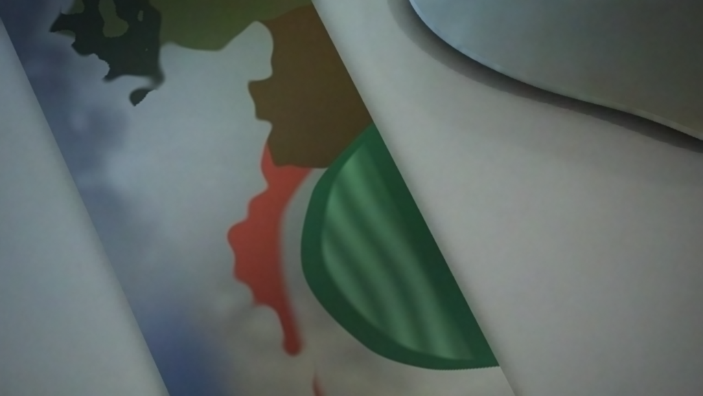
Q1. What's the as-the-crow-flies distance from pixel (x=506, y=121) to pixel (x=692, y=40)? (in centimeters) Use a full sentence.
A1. The actual distance between pixel (x=506, y=121) and pixel (x=692, y=40) is close to 5.2 centimetres.

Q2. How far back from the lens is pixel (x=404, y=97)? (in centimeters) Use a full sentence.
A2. Relative to the camera, pixel (x=404, y=97) sits at a depth of 64.3 centimetres.

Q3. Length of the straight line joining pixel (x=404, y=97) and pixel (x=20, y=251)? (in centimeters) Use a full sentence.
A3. Between pixel (x=404, y=97) and pixel (x=20, y=251), the distance is 10.6 centimetres.

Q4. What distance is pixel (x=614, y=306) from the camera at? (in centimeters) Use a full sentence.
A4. The distance between the lens and pixel (x=614, y=306) is 61.4 centimetres.

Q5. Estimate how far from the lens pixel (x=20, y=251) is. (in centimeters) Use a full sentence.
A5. In this image, the depth of pixel (x=20, y=251) is roughly 63.5 centimetres.

